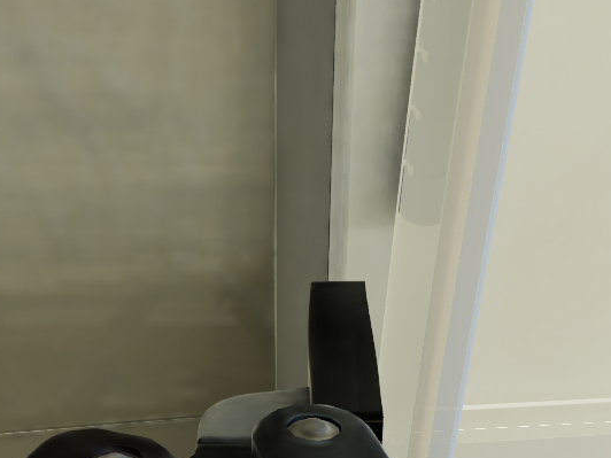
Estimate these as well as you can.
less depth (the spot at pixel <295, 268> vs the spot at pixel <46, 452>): the spot at pixel <46, 452>
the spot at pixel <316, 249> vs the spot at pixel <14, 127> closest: the spot at pixel <316, 249>
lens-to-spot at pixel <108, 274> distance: 21.2 in
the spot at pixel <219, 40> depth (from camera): 19.0 in
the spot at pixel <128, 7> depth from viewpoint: 18.5 in
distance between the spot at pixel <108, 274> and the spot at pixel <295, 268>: 4.2 in
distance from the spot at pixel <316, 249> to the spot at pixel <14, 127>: 6.1 in
